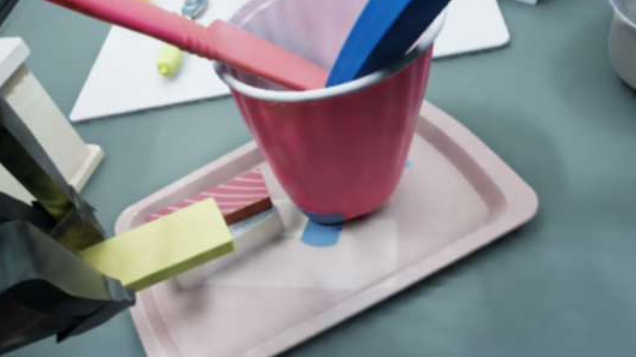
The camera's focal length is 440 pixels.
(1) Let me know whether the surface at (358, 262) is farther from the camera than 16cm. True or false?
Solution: True.
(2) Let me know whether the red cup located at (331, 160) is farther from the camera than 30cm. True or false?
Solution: False.
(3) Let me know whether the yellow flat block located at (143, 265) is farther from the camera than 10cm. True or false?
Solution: True.
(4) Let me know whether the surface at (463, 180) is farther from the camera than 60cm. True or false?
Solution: False.
